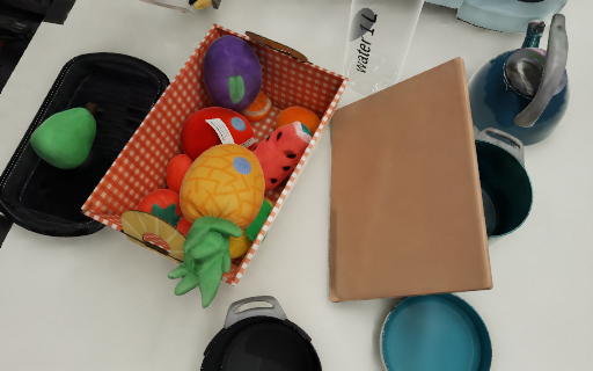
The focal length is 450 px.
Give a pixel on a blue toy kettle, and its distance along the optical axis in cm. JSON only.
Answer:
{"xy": [535, 128], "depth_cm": 55.0}

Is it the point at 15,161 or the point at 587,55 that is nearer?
the point at 15,161

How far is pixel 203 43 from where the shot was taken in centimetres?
53.1

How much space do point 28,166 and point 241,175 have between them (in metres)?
0.310

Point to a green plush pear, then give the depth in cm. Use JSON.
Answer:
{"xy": [61, 139], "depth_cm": 53.6}

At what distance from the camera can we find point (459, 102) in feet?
1.553

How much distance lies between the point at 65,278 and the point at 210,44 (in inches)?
12.81

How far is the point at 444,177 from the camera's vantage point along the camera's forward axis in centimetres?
45.9

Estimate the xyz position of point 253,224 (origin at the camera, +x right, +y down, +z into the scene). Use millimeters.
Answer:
(-48, 43, 499)

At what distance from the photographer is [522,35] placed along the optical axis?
2.135ft

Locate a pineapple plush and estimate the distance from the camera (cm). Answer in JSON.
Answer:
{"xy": [207, 190], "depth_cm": 43.4}

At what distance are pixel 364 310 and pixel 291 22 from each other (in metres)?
0.420

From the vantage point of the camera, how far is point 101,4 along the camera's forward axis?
68.7 centimetres

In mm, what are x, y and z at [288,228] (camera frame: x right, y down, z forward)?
(-9, 53, 549)

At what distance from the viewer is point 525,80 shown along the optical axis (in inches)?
20.85

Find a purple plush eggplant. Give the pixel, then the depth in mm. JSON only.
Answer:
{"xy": [229, 63], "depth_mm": 508}

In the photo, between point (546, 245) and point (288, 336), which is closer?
point (288, 336)

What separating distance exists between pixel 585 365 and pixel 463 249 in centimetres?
21.5

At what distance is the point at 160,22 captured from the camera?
672mm

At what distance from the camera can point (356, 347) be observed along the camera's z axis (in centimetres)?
49.8

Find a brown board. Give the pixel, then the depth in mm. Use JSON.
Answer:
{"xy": [403, 172], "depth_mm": 494}

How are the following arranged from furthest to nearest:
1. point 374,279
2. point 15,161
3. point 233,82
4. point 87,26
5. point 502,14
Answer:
1. point 87,26
2. point 502,14
3. point 15,161
4. point 233,82
5. point 374,279
